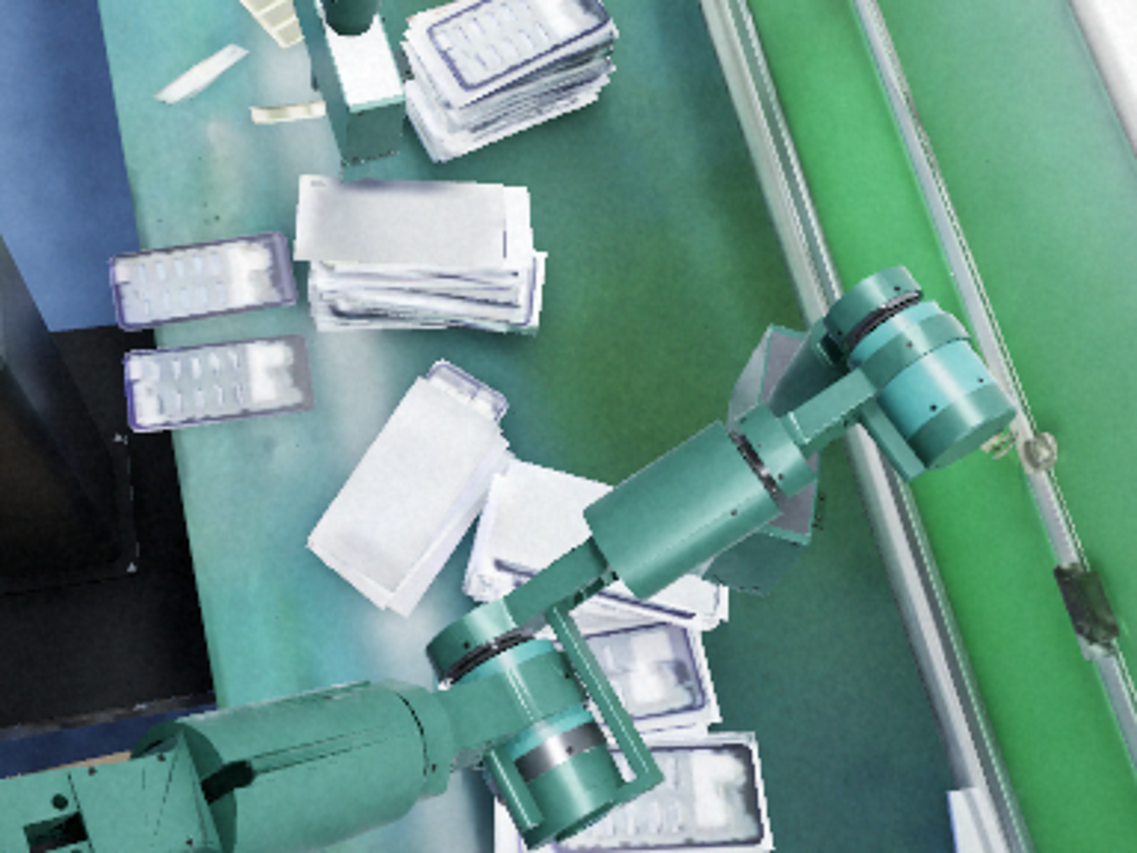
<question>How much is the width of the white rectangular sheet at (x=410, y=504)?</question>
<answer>~8.6 cm.</answer>
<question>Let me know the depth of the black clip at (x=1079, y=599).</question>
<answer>~88.2 cm.</answer>
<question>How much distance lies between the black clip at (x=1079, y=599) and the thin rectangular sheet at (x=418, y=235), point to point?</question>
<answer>~60.4 cm.</answer>
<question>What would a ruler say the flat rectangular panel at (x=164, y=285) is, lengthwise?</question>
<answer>~16.2 cm.</answer>
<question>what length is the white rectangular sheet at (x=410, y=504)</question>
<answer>~17.7 cm.</answer>
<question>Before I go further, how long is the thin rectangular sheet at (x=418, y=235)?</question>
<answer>~18.2 cm.</answer>
